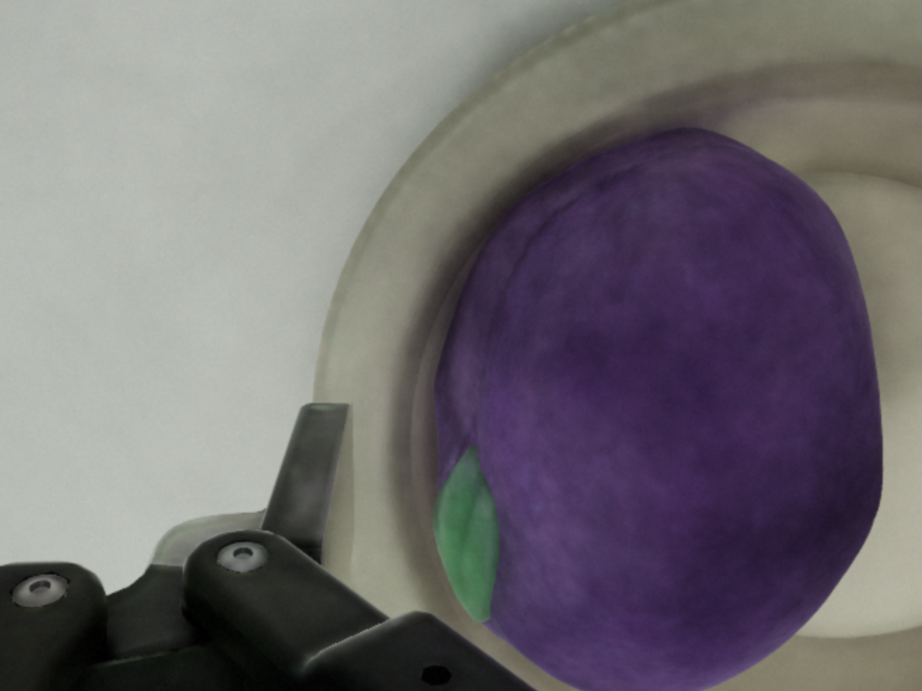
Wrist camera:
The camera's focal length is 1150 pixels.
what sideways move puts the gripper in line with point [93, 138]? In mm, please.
102 mm to the left
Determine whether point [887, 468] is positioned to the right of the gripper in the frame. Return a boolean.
true
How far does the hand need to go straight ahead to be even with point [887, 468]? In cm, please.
around 3 cm
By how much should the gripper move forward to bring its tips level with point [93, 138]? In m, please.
around 0.07 m
